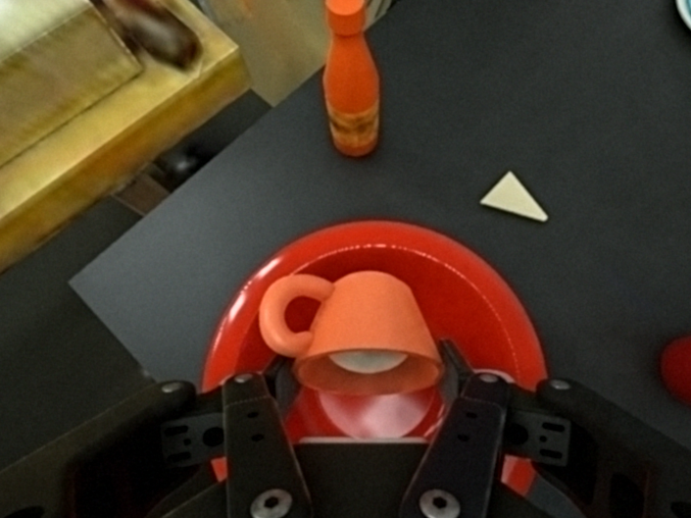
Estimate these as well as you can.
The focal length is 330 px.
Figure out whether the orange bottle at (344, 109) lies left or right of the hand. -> Left.
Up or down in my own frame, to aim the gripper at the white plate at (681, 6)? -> Up.
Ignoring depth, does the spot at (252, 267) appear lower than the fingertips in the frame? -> No.
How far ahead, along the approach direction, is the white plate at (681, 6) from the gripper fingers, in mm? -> 171 mm.
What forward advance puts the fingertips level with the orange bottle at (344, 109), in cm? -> 7.6 cm.
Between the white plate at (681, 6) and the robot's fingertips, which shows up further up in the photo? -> The white plate at (681, 6).
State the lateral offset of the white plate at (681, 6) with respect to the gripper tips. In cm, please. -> 26.3 cm right.
